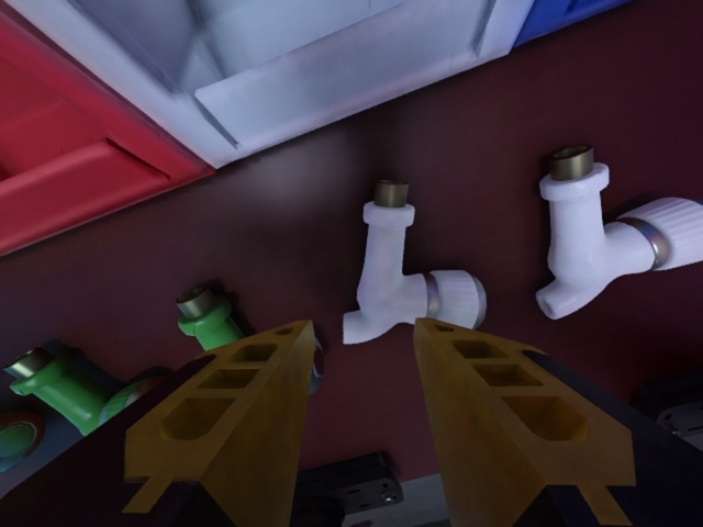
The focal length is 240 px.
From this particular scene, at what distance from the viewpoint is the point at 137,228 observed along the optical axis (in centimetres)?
13.8

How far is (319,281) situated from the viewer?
0.162m

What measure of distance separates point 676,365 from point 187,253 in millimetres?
436

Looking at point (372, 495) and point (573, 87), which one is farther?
point (372, 495)

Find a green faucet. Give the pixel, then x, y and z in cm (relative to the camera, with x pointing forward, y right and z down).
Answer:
(210, 312), at (14.1, -8.4, 2.9)

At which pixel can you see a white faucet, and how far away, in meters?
[424,291], 0.136 meters

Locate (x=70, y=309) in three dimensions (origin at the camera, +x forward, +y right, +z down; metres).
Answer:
(0.160, -0.189, 0.031)

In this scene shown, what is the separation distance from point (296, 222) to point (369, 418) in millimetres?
212

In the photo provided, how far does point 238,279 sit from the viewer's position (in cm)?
15.7

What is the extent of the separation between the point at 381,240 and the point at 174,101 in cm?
9.4

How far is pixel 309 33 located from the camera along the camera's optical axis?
10.1 centimetres

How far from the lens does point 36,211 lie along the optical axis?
8.9cm

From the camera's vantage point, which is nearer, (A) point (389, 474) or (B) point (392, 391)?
(B) point (392, 391)

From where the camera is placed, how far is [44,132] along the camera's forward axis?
112mm

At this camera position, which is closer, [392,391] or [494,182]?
[494,182]

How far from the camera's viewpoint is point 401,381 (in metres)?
0.215

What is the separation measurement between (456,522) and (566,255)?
0.145 m

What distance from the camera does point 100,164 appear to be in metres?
0.079

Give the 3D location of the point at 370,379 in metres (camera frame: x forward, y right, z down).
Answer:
(0.211, 0.017, 0.103)
